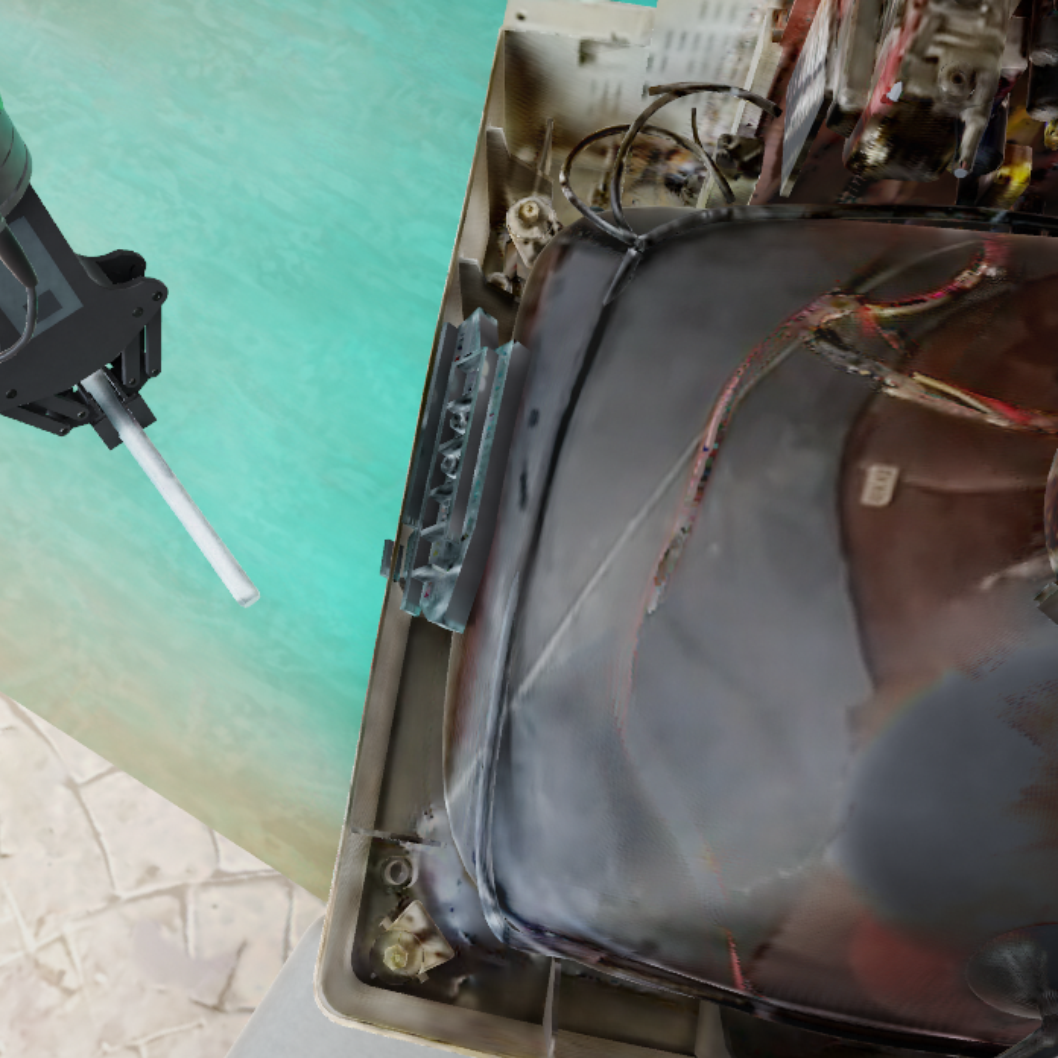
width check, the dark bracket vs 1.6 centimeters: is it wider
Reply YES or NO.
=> YES
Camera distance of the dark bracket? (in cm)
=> 48.2
